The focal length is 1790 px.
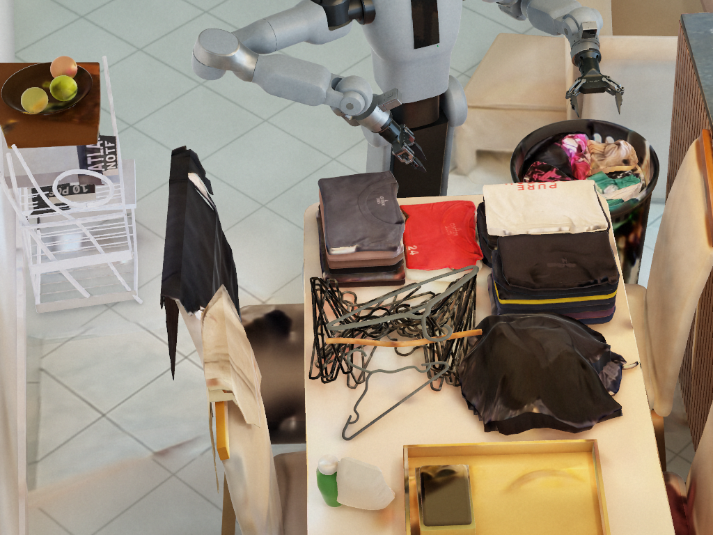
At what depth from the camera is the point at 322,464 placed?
3865mm

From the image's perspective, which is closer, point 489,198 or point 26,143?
point 489,198

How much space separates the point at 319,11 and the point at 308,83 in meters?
0.23

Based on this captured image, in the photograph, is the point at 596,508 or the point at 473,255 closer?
the point at 596,508

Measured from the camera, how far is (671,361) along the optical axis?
445.9cm

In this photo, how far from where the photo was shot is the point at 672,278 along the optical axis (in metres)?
4.42

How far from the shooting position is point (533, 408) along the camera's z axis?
13.294ft

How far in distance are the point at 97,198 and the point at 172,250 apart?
148.5 cm

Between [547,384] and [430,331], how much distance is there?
339 mm

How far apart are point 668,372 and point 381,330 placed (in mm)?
755

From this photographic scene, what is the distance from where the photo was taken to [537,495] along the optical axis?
3.94 m

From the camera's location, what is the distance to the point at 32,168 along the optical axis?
17.936 feet

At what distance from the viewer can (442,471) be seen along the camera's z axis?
394.0 centimetres

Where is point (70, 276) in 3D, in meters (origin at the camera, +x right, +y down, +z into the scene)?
(-0.878, 0.029, 5.501)

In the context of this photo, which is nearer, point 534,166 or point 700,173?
point 700,173

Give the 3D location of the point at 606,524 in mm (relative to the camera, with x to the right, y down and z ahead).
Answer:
(535, 549, 3829)

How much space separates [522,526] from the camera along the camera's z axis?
387.5cm
